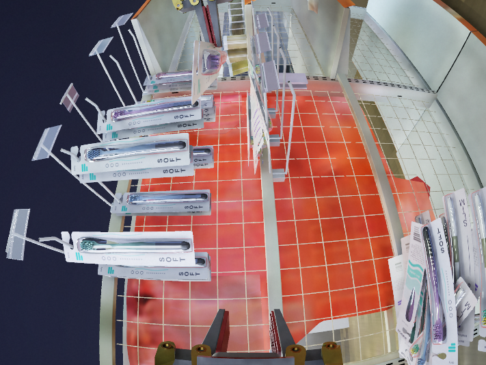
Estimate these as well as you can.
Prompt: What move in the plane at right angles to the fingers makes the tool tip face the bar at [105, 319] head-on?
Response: left: 31.1 cm / down: 16.5 cm

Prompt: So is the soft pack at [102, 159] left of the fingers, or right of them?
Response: left

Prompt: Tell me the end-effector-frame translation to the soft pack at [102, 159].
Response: left: 24.8 cm / up: 16.1 cm / forward: 19.4 cm

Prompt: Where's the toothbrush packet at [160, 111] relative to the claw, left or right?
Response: left

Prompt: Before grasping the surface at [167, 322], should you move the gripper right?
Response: no

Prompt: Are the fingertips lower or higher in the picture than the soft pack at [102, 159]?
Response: lower

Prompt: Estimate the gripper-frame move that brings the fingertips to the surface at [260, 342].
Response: right: 2.1 cm / down: 23.2 cm / forward: 33.0 cm

